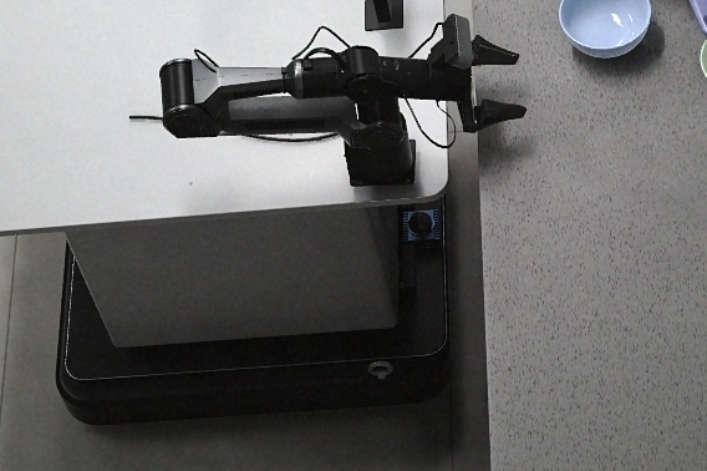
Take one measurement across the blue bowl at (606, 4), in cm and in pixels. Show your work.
True size ≈ 13.1 cm
Opposite edges: (559, 17), (650, 17)
Size in the image = 650 − 559 = 91 px
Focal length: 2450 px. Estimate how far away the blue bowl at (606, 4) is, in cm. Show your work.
Depth = focal length × true size ÷ size in the image = 2450 × 13.1 ÷ 91 = 352.7 cm
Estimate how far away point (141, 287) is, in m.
4.045
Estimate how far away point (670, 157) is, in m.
3.423
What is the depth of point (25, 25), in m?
3.883
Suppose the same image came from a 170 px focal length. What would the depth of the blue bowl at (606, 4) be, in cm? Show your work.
Depth = focal length × true size ÷ size in the image = 170 × 13.1 ÷ 91 = 24.5 cm
